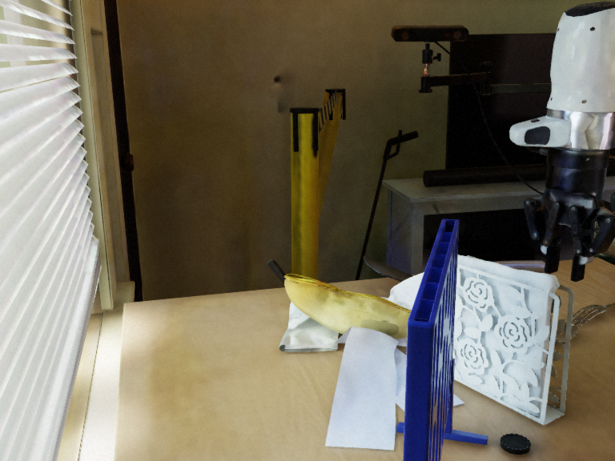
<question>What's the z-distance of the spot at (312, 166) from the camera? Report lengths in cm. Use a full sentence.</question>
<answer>From where the picture was taken, the spot at (312, 166) is about 143.6 centimetres away.</answer>
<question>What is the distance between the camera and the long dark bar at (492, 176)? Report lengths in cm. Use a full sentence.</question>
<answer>In this image, the depth of the long dark bar at (492, 176) is roughly 254.4 centimetres.</answer>
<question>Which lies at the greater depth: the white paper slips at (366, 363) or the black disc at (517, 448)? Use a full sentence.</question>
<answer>Of the white paper slips at (366, 363) and the black disc at (517, 448), the one sitting further away is the white paper slips.</answer>
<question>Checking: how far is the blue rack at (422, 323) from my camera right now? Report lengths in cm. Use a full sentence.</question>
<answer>The camera sees the blue rack at (422, 323) at a depth of 41.4 centimetres.</answer>
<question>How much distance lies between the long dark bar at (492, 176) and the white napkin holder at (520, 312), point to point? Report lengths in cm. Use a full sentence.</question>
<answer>The estimated distance from the white napkin holder at (520, 312) to the long dark bar at (492, 176) is 188.6 centimetres.</answer>
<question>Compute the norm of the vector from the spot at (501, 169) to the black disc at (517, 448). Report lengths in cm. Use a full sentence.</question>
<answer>From the spot at (501, 169) to the black disc at (517, 448) it is 199.4 centimetres.</answer>
